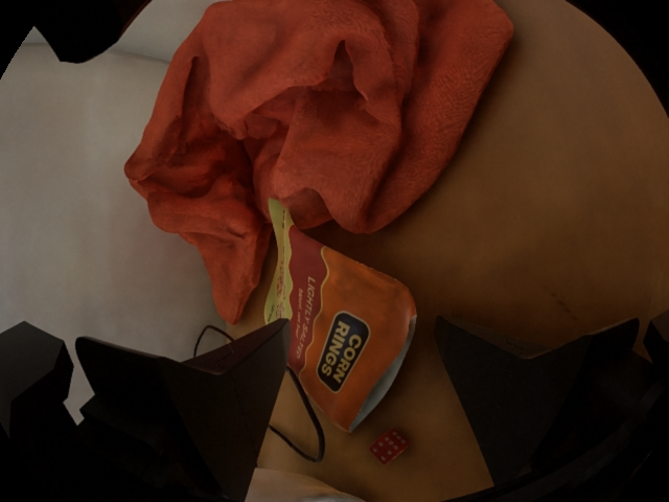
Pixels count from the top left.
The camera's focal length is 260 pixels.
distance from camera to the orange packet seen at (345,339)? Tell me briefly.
It's about 5 inches away.
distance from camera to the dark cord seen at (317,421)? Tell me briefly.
It's about 5 inches away.
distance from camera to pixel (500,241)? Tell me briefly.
It's about 4 inches away.
